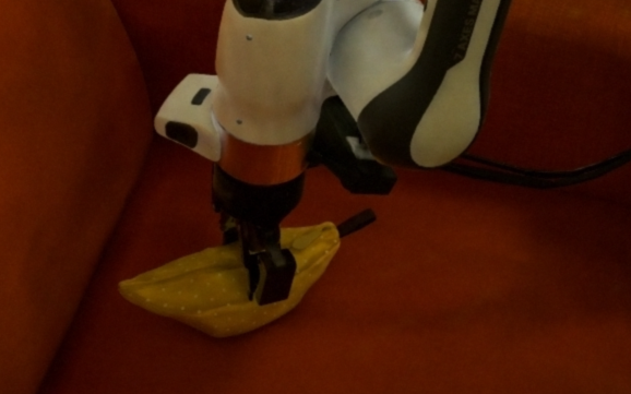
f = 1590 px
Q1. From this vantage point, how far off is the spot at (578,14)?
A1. 1.41 metres

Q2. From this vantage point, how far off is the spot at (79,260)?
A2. 1.44 metres

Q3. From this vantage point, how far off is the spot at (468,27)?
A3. 1.16 metres

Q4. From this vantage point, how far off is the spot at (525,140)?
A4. 1.52 metres

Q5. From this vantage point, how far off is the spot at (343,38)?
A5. 1.24 metres

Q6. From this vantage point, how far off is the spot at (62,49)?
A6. 1.42 metres

